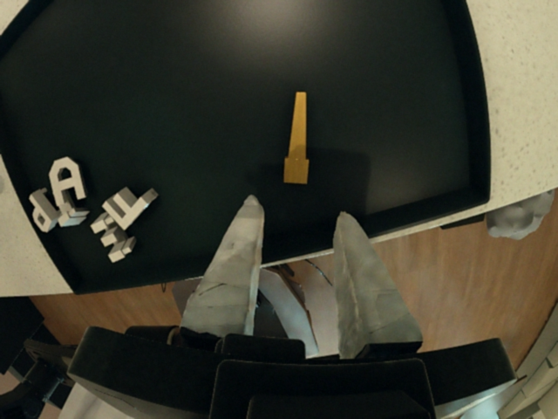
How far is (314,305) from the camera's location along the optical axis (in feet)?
4.256

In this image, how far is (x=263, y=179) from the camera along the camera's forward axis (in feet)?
0.504

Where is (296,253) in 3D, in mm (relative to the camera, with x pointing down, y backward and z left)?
(26, -155, -11)

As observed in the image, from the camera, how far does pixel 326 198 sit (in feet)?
0.515

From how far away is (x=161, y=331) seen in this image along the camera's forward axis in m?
0.468

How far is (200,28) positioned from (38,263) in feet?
0.954

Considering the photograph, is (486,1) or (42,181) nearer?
(486,1)

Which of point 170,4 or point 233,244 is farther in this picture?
point 170,4

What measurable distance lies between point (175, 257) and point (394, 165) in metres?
0.159

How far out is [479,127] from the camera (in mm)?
121

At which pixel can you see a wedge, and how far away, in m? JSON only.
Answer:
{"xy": [299, 162], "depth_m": 0.143}

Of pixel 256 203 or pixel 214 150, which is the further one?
pixel 214 150

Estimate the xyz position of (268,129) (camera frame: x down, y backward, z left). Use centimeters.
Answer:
(-4.4, -14.1, 0.6)

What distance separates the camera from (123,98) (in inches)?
5.26

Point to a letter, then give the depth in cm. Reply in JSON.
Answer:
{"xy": [60, 185], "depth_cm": 13.7}

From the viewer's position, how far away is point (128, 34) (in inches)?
4.58

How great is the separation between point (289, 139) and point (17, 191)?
0.751 feet

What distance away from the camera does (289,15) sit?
113 millimetres

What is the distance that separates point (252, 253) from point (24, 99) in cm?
22.4
